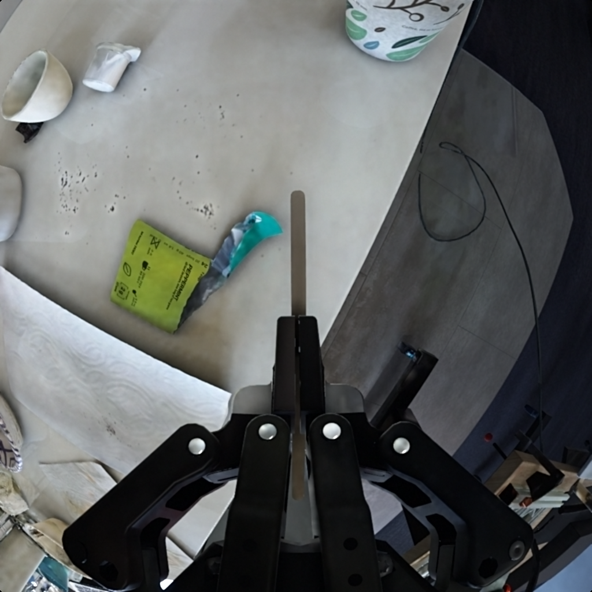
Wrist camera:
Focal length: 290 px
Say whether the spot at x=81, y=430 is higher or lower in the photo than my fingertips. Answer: In the photo, the spot at x=81, y=430 appears lower than the fingertips.
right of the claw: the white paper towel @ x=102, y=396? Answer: No.
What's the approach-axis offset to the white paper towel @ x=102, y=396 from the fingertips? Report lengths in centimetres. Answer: 1.5 cm more.
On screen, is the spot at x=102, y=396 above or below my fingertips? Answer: In the image, the spot at x=102, y=396 is below the fingertips.
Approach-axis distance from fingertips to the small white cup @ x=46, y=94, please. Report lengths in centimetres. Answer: Roughly 12.0 cm.
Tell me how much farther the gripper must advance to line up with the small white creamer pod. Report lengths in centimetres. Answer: 14.4 cm from the fingertips.
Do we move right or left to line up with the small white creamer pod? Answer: The small white creamer pod? left.
